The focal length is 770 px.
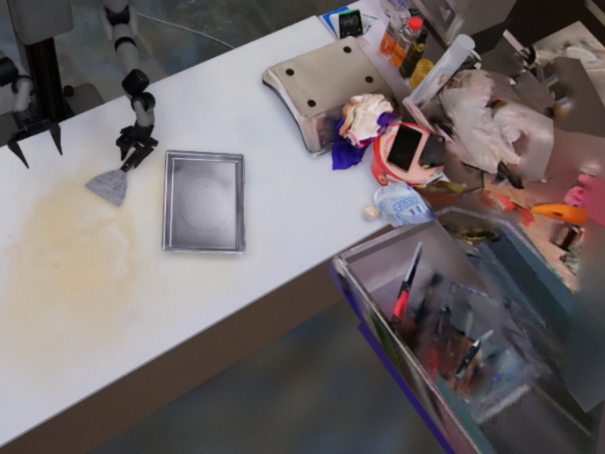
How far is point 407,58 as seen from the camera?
2.635m

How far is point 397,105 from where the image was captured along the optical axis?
102.20 inches

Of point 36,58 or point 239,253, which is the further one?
point 36,58

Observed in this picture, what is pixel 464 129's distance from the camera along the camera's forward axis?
2.608 metres

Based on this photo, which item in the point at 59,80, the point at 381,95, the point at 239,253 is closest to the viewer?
the point at 239,253

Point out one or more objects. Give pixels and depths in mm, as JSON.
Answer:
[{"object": "red capped bottle", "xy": [395, 59], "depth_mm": 2702}, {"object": "purple cloth", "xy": [348, 151], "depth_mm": 2486}, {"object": "metal scraper", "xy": [108, 181], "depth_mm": 2321}, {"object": "white bags", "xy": [484, 131], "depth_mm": 2576}, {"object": "silver metal tray", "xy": [204, 180], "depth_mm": 2367}, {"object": "beige scale", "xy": [309, 82], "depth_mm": 2526}]

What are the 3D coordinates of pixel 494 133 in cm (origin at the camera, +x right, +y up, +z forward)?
(63.8, 30.9, 256.5)

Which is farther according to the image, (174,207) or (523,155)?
(523,155)

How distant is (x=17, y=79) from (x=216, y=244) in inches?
27.85

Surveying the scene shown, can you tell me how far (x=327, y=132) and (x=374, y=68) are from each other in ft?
0.972

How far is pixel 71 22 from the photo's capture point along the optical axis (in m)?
2.396

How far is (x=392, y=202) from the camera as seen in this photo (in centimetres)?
238.3

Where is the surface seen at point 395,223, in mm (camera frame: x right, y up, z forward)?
(290, 11, 2409)

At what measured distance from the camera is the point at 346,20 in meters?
2.694

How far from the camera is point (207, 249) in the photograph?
224.7 cm

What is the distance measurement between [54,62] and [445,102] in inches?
53.42

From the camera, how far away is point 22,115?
2.001 m

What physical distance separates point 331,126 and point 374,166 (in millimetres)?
192
